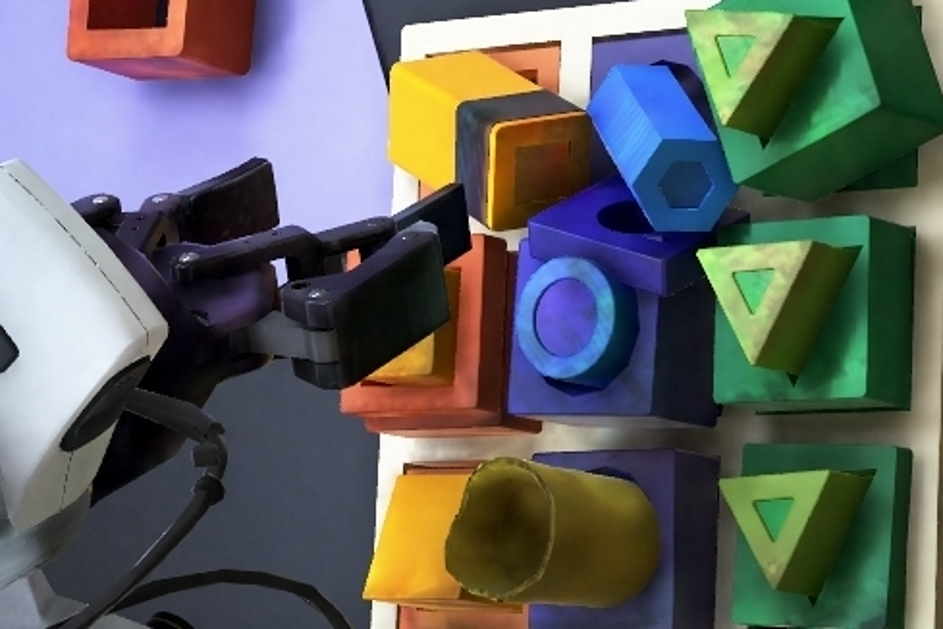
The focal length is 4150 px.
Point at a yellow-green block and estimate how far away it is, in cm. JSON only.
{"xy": [803, 531], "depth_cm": 121.4}
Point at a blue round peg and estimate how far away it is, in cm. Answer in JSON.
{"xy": [573, 301], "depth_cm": 125.8}
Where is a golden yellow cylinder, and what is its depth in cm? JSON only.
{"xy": [598, 541], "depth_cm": 122.5}
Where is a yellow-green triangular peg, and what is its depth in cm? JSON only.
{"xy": [735, 62], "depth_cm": 121.8}
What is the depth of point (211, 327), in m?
1.151
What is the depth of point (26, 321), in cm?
106.4
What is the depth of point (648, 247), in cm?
124.9
